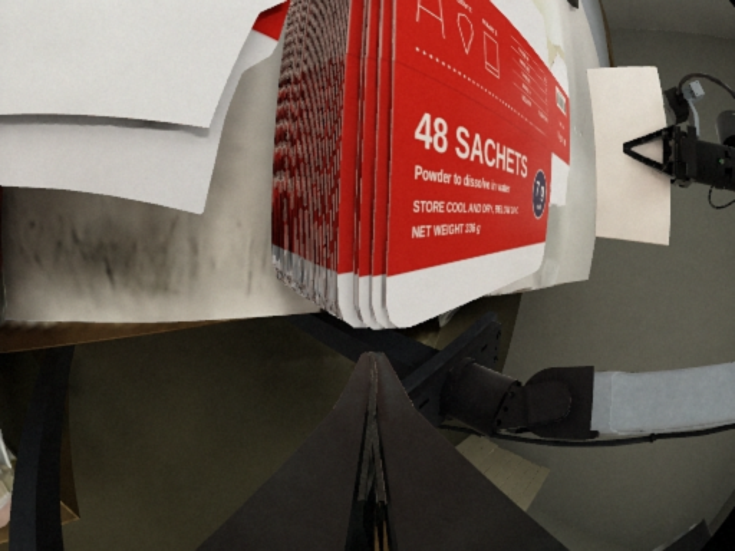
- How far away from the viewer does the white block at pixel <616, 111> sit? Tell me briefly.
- That's 29.6 cm.
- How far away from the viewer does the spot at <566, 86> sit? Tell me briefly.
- That's 27.9 cm.
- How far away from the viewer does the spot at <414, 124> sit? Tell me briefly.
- That's 12.1 cm.
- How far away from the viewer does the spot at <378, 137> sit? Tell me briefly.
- That's 11.3 cm.
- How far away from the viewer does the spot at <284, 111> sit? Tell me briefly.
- That's 14.2 cm.
